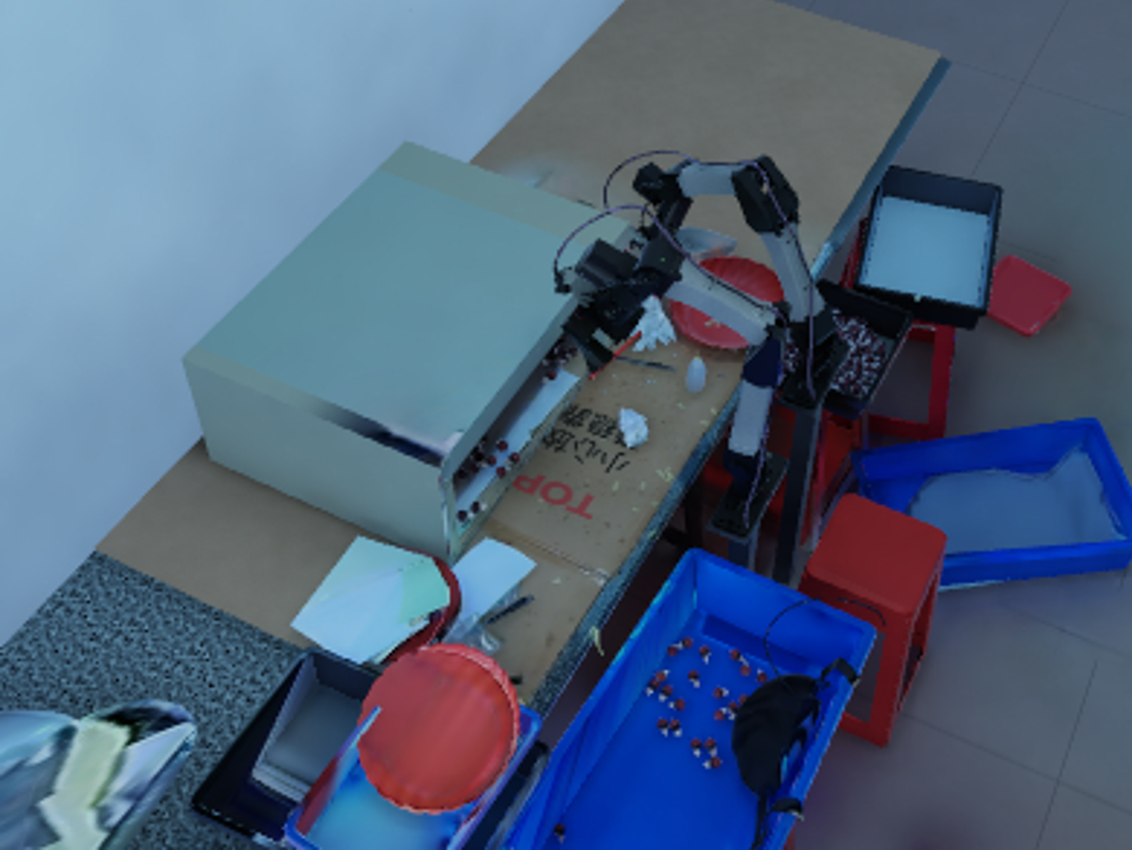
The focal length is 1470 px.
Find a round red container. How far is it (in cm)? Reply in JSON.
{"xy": [448, 723], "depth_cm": 223.5}
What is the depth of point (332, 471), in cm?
253.2
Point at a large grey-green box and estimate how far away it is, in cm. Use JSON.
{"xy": [413, 361], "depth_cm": 253.8}
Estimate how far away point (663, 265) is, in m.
2.350
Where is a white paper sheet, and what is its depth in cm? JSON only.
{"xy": [474, 578], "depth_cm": 254.7}
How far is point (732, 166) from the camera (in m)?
2.817
